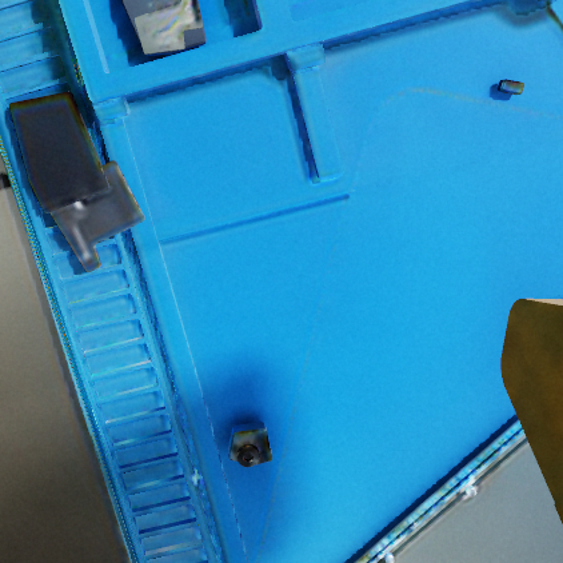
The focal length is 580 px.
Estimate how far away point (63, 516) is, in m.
0.157
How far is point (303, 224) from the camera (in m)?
0.139
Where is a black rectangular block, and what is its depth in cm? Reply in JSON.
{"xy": [100, 198], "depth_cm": 13.5}
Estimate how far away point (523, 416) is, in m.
0.089
